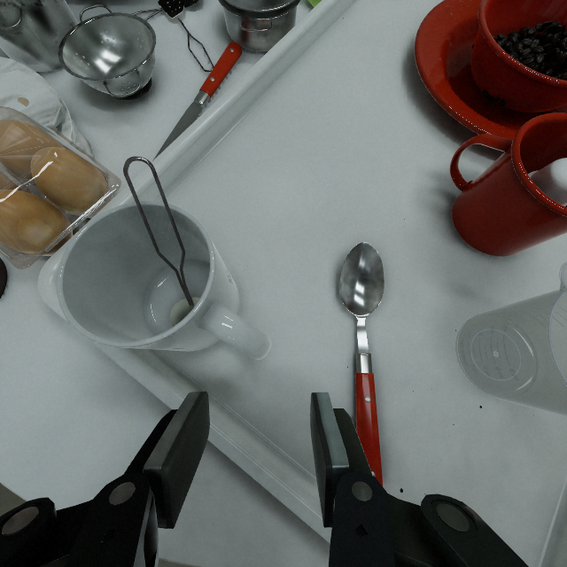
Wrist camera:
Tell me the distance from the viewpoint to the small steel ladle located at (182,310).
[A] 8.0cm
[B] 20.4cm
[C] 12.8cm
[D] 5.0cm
B
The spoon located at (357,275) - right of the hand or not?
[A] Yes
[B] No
A
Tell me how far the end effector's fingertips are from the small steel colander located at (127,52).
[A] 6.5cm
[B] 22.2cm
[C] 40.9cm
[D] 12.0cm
C
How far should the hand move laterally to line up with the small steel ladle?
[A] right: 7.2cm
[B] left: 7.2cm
B
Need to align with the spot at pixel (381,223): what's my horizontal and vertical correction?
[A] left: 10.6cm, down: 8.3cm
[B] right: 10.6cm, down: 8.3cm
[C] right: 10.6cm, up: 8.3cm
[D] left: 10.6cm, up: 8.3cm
C
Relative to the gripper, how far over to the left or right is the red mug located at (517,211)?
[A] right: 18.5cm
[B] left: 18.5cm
A
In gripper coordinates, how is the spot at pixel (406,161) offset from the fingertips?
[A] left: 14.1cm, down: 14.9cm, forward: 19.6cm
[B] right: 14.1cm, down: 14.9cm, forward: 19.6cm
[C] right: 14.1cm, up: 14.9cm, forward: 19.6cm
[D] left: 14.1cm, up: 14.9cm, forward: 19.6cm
C
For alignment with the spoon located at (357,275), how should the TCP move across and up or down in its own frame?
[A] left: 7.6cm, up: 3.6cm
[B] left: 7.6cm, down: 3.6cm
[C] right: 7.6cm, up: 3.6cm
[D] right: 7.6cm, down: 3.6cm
C
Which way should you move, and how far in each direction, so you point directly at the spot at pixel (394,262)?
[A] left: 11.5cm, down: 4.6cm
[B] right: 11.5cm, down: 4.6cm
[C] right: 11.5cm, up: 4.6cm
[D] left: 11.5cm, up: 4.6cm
C
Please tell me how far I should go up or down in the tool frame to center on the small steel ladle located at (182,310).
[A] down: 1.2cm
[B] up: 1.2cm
B
